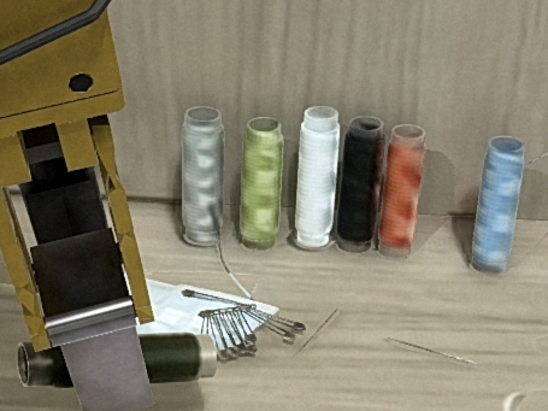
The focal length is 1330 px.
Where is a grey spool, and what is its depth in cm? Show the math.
Position in the image: (200, 185)
Edge pixels: (203, 106), (203, 243)
Size in the image = 243 - 106 = 137 px
True size ≈ 5.8 cm
Distance = focal length * true size / size in the image = 1330 * 5.8 / 137 = 56.3 cm
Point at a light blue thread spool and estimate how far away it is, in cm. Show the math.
Position in the image: (500, 156)
Edge pixels: (487, 273), (507, 136)
Size in the image = sqrt((507 - 487)^2 + (273 - 136)^2) = 138 px
True size ≈ 5.7 cm
Distance = focal length * true size / size in the image = 1330 * 5.7 / 138 = 54.9 cm
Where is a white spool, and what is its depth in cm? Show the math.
Position in the image: (320, 209)
Edge pixels: (312, 247), (321, 106)
Size in the image = sqrt((321 - 312)^2 + (247 - 106)^2) = 141 px
True size ≈ 6.0 cm
Distance = focal length * true size / size in the image = 1330 * 6.0 / 141 = 56.6 cm
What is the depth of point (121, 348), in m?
0.384
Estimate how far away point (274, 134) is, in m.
0.532
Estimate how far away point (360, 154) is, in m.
0.536
